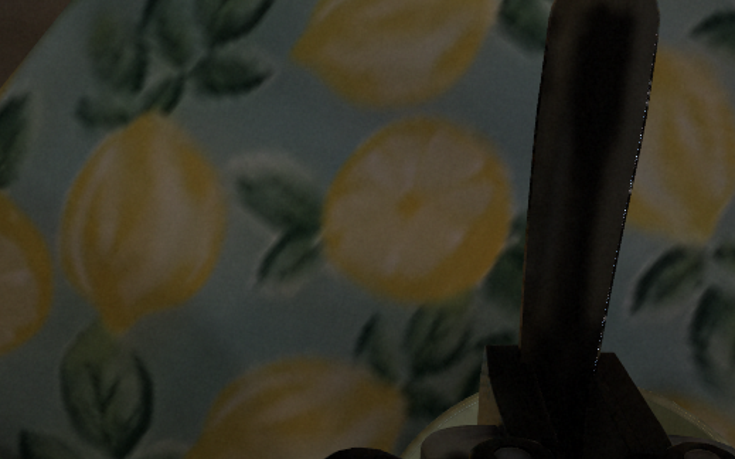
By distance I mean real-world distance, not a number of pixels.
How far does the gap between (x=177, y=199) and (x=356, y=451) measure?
0.970ft

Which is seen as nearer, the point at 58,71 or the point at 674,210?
the point at 674,210

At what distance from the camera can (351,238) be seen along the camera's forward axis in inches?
15.79

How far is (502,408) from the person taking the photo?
14.7cm

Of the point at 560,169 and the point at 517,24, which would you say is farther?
the point at 517,24

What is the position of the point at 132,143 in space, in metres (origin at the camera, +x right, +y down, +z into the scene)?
(-0.100, -0.036, 0.412)

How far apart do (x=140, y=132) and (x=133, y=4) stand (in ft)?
0.184

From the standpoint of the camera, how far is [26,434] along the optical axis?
0.410 m

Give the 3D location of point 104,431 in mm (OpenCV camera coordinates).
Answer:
(-110, 84, 407)

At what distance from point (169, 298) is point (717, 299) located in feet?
0.739

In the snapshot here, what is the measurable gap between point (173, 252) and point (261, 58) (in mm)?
90

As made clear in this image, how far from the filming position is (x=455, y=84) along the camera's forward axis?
400 millimetres

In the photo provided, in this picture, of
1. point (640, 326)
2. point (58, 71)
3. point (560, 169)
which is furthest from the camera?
point (58, 71)

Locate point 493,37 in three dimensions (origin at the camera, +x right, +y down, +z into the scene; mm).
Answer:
(52, -80, 399)

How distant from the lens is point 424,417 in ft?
1.293

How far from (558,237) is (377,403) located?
251 mm

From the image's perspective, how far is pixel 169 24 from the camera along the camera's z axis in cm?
41.4

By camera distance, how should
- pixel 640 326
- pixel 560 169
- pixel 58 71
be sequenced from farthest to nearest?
pixel 58 71
pixel 640 326
pixel 560 169

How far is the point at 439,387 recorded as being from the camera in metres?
0.394

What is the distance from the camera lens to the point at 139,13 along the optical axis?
1.368 ft

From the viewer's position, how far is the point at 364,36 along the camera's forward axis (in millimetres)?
405

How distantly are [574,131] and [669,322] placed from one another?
25.3 cm

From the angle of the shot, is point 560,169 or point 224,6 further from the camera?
point 224,6
